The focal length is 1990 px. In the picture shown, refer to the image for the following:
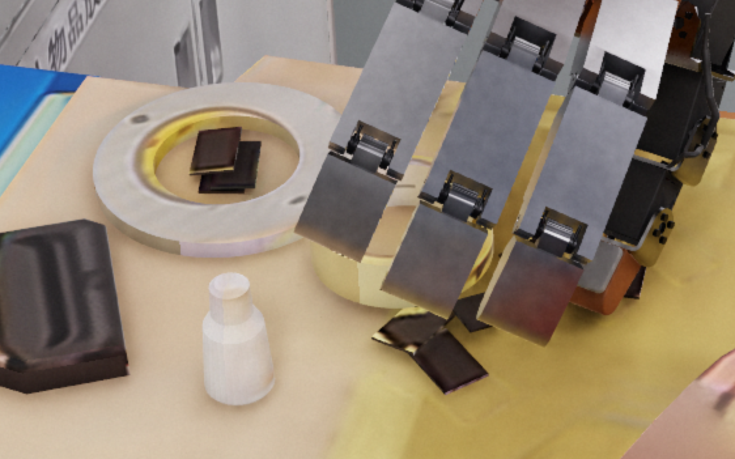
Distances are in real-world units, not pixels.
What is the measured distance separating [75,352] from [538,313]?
0.803 ft

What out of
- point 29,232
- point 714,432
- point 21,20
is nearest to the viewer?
point 714,432

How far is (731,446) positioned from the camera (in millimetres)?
649

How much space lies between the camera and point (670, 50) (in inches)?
36.50

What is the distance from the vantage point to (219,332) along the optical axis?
0.880 m

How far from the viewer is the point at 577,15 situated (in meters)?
0.789

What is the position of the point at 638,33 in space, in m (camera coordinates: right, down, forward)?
(0.109, -0.079, 0.794)

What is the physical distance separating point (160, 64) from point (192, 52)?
85 millimetres

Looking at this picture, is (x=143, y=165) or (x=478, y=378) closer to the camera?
(x=478, y=378)

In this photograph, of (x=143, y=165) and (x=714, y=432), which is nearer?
(x=714, y=432)

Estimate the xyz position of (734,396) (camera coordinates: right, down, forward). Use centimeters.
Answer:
(12.1, 5.5, 65.5)

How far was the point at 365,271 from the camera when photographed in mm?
933

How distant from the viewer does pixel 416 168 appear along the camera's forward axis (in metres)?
0.991

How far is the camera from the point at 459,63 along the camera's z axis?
250.0 cm

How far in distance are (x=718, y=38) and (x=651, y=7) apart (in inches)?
5.39

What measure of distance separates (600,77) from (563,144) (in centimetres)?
3.6

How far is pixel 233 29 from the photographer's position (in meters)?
1.771
